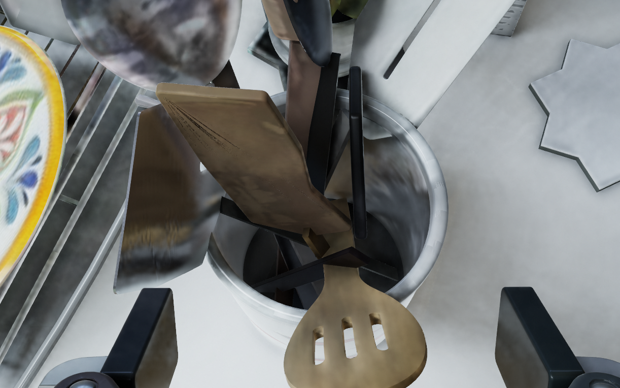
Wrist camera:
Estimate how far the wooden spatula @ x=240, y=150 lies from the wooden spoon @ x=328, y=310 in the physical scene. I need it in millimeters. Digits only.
88

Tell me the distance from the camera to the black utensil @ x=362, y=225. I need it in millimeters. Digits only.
376

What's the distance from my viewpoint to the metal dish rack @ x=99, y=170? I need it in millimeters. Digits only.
543

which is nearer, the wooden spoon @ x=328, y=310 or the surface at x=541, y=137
wooden spoon @ x=328, y=310

